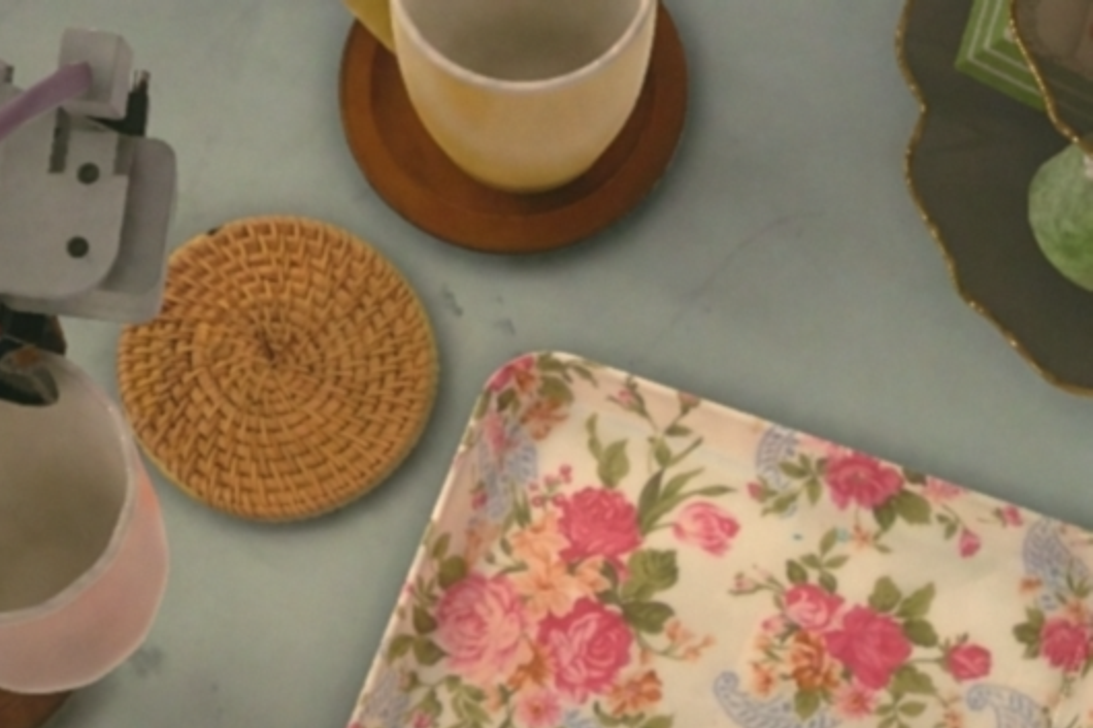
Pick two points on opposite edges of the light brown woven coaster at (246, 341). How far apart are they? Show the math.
Actual span ≈ 10.1 cm
Opposite edges: (192, 498), (366, 241)
Span in pixels = √((366 − 192)² + (498 − 241)²) = 310 px
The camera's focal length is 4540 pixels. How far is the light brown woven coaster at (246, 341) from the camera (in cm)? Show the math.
Depth = focal length × actual span ÷ span in pixels = 4540 × 10.1 ÷ 310 = 147.9 cm
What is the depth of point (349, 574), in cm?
142.2
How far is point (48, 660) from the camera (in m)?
1.30
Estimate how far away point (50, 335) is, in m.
1.27
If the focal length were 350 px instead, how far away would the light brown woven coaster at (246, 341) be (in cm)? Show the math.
Depth = focal length × actual span ÷ span in pixels = 350 × 10.1 ÷ 310 = 11.4 cm
